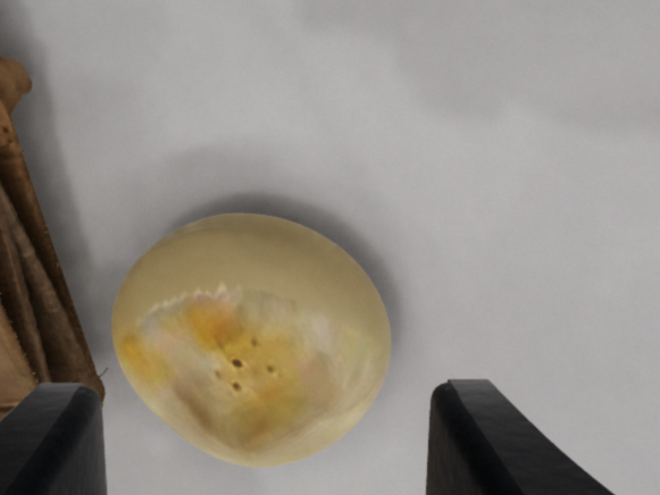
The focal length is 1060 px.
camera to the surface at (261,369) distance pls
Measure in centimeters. 27.7 cm
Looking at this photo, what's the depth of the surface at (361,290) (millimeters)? 284 mm
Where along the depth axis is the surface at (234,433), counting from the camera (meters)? 0.286 m
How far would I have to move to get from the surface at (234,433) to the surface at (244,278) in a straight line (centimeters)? 4.4 cm
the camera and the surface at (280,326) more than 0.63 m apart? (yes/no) No
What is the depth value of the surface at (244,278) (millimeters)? 273 mm
